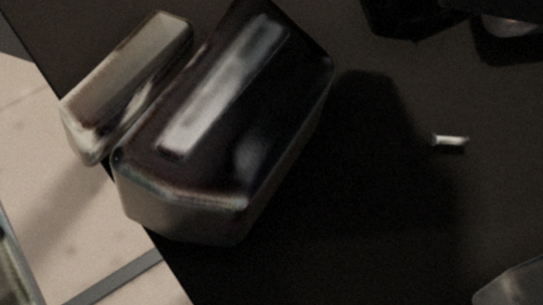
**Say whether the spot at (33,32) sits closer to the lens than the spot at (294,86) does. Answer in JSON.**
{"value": false}

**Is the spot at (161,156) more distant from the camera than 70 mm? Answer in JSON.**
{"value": true}

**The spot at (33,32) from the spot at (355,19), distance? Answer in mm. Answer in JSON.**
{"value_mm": 90}

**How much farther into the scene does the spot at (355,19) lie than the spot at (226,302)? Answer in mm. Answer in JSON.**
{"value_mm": 37}

